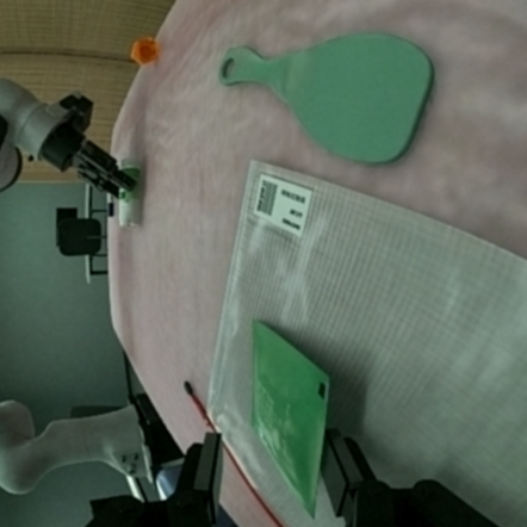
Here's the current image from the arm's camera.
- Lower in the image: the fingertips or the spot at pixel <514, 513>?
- the spot at pixel <514, 513>
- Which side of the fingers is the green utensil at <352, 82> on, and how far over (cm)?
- right: 4 centimetres
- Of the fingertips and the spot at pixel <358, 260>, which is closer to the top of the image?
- the spot at pixel <358, 260>
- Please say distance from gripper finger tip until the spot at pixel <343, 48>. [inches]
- 7 inches
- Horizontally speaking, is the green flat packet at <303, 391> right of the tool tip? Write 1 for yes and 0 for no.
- 1
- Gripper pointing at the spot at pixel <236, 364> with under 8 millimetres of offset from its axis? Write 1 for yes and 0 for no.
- 0
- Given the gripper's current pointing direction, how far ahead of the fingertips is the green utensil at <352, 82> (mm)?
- 14 millimetres
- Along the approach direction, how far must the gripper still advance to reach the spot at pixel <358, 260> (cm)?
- 2 centimetres
